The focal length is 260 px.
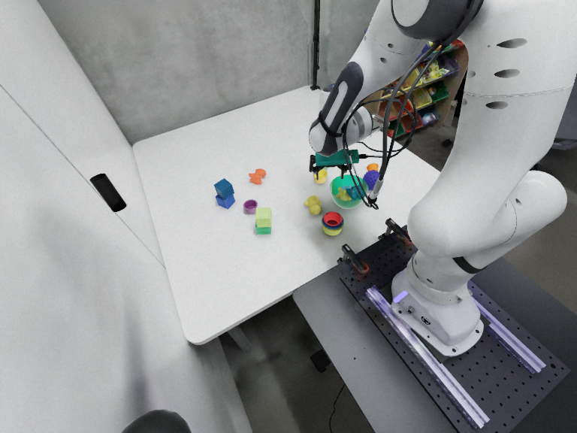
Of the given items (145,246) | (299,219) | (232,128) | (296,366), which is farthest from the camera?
(232,128)

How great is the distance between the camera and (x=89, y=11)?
1074 mm

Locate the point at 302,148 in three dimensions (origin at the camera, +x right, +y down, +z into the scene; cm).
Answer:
(7.2, -35.0, 136.3)

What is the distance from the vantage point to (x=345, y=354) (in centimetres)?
65.9

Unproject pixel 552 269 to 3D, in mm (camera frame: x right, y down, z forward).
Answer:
(1501, 301, 1503)

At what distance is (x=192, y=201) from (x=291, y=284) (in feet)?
1.960

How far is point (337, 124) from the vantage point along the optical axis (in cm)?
61.5

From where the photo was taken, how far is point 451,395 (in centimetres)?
57.9

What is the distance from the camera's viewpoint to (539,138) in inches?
12.78

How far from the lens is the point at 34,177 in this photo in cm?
43.1

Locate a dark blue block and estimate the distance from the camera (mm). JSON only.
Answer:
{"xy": [224, 191], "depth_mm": 1064}

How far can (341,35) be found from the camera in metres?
1.804

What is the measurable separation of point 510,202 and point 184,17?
148.2 centimetres

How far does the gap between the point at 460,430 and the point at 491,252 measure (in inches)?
15.25

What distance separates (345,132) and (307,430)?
4.000 feet

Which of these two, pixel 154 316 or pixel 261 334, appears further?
pixel 261 334

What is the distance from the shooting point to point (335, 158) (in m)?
0.805

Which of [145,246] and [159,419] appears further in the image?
[145,246]
